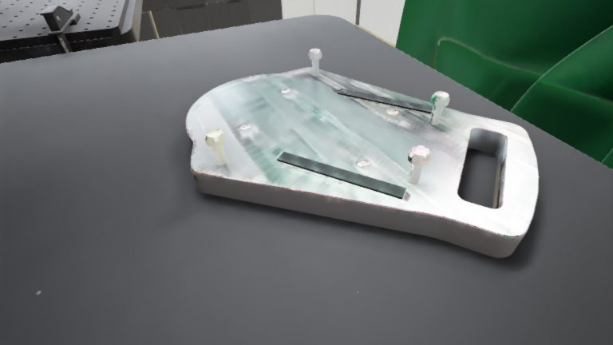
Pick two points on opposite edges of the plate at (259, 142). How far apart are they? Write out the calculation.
Actual span ≈ 27.6 cm
Edge pixels: (192, 105), (538, 182)
Span in the image = √((538 - 192)² + (182 - 105)²) = 354 px
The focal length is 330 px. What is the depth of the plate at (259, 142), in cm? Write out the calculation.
Depth = focal length × actual span / span in the image = 330 × 27.6 / 354 = 25.7 cm
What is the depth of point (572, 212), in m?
0.221
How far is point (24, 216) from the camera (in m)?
0.229
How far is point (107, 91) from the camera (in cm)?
36.9
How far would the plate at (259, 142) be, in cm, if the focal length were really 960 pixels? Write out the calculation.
Depth = focal length × actual span / span in the image = 960 × 27.6 / 354 = 74.8 cm
